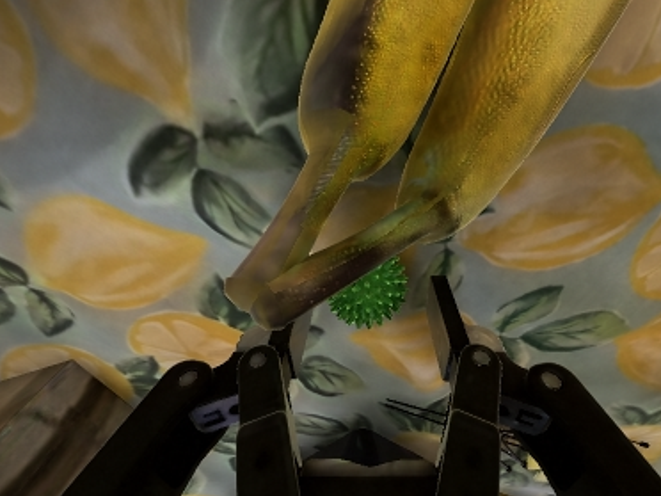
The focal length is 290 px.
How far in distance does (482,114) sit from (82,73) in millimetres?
134

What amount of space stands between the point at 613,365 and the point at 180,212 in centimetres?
25.5

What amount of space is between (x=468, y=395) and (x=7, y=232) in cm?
20.8

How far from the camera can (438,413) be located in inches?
7.59

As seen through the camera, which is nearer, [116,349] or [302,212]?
[302,212]

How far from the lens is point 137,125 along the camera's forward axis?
11.6cm

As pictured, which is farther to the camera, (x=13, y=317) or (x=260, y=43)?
(x=13, y=317)

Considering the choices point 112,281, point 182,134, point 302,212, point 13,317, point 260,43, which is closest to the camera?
point 302,212

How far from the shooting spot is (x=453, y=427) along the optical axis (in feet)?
0.219

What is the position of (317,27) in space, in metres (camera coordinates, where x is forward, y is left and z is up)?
(0.090, 0.002, 0.069)

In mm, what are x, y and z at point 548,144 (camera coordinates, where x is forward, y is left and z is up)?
(104, -89, 42)

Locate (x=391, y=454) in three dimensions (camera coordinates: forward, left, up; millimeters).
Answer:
(199, -46, -140)

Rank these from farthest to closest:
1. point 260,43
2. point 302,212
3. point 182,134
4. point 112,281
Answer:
point 112,281 → point 182,134 → point 260,43 → point 302,212

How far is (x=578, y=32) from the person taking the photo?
2.51 inches

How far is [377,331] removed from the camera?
15.8 cm

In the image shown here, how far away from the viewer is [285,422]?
0.074 metres

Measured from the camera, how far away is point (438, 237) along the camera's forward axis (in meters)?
0.075

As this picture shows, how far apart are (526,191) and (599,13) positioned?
6.6 cm

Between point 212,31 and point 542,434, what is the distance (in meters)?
0.167

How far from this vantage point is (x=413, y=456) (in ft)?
0.703

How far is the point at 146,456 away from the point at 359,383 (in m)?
0.136

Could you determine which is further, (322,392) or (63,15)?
(322,392)

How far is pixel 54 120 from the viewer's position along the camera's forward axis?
12.4 centimetres
